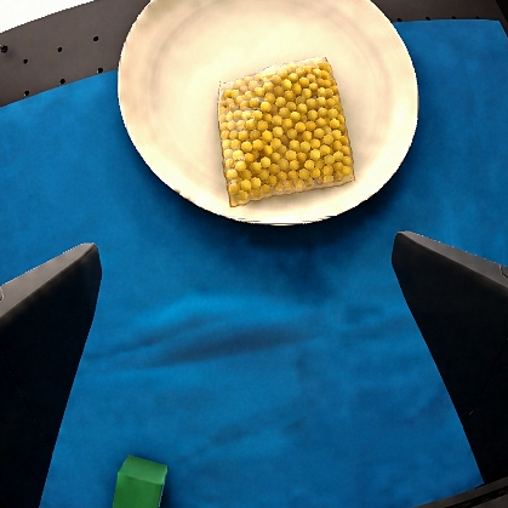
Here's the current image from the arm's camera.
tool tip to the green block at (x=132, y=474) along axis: 1.2 inches.
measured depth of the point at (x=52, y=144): 10.3 inches.
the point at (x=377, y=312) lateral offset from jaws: 3.8 inches to the right.
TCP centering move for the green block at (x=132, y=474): 2.3 inches to the left, 6.7 inches down.
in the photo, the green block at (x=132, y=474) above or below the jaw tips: Below.
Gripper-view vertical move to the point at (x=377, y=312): Down.
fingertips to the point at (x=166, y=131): 6.5 inches.
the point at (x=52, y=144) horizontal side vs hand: Left.
